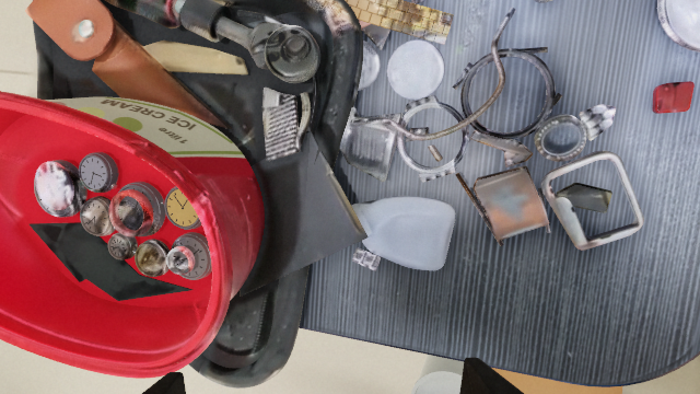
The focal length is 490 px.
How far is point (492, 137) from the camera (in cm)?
24.1
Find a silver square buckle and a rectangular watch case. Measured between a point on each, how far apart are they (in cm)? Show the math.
Silver square buckle: pixel (557, 205), depth: about 23.5 cm
Rectangular watch case: pixel (521, 212), depth: about 23.9 cm
Gap across the image: about 1.6 cm
Depth gap = 23.9 - 23.5 = 0.4 cm
Distance = sqrt(gap across the image^2 + depth gap^2) = sqrt(1.6^2 + 0.4^2) = 1.6 cm
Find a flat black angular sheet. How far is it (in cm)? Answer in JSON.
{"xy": [118, 275], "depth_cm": 29.7}
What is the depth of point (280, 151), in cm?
25.7
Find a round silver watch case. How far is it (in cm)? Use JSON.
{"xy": [560, 128], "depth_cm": 23.0}
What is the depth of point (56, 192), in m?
0.288
